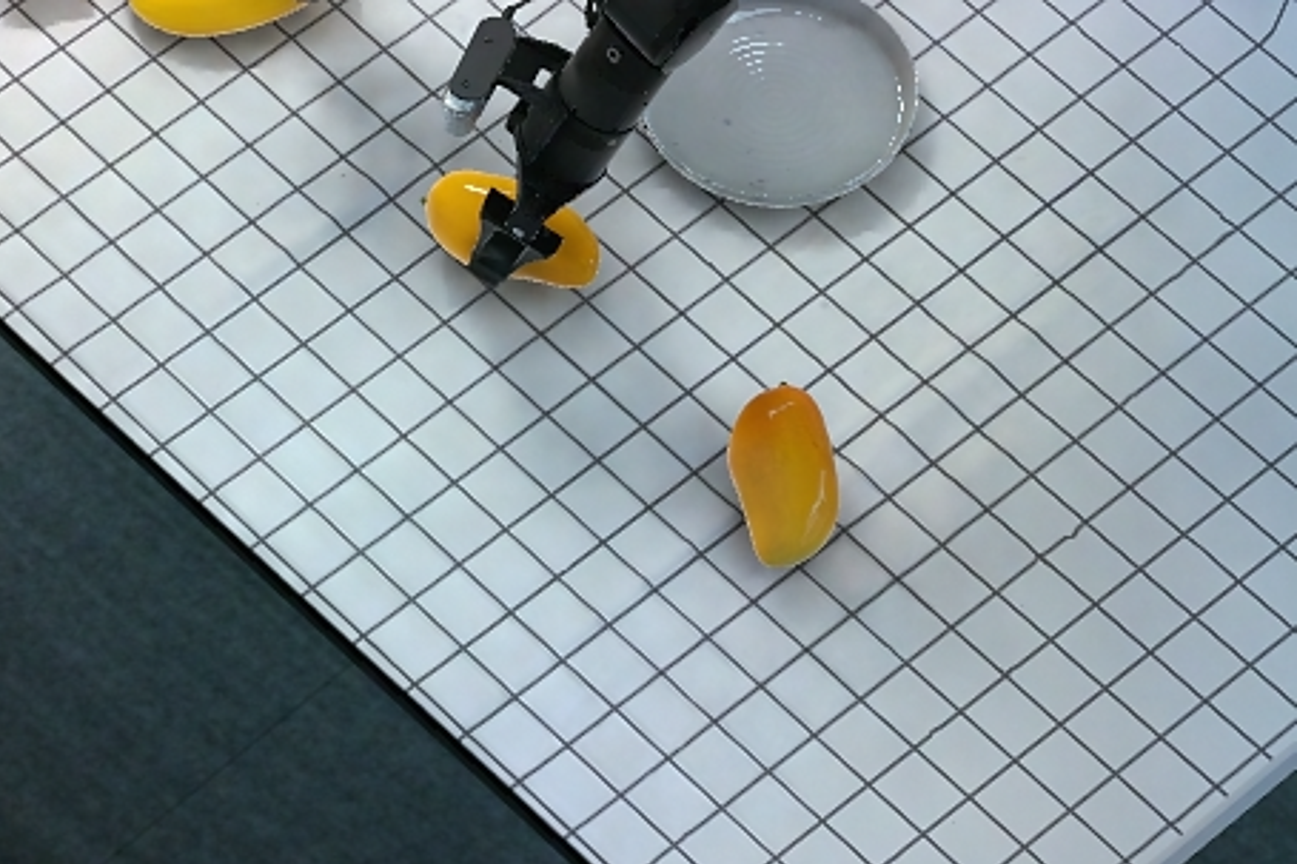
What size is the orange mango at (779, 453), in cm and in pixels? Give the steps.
Physical size: about 11.0 cm
Edge pixels: (760, 393), (812, 555)
Size in pixels = sqrt((812 - 760)^2 + (555 - 393)^2) = 170 px
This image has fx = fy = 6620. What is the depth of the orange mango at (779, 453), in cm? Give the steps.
Depth = focal length * physical size / size in pixels = 6620 * 11.0 / 170 = 428.4 cm
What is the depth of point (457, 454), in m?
4.177
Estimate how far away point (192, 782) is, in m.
4.920
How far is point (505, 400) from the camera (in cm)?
420.0
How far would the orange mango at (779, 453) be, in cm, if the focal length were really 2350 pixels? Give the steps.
Depth = focal length * physical size / size in pixels = 2350 * 11.0 / 170 = 152.1 cm
